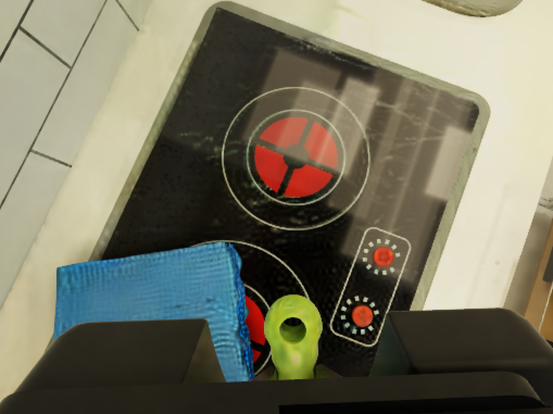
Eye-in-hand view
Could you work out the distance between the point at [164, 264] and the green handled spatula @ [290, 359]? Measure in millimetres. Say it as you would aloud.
one hundred four millimetres
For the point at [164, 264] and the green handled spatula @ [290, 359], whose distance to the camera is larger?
the point at [164, 264]
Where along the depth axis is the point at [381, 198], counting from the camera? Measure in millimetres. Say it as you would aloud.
two hundred fourteen millimetres
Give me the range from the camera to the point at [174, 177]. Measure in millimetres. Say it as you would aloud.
two hundred twenty-three millimetres
